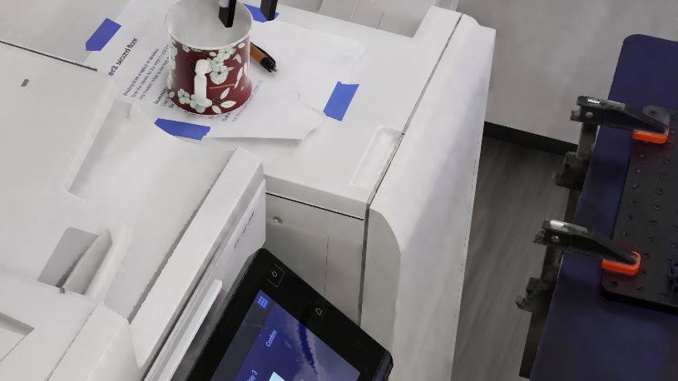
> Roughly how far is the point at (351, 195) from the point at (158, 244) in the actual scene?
0.7 ft
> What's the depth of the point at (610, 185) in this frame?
6.5 ft
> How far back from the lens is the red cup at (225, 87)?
6.3 ft
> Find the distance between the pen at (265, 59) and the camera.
6.6 ft
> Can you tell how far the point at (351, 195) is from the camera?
6.2 ft
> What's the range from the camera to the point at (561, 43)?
10.4 ft
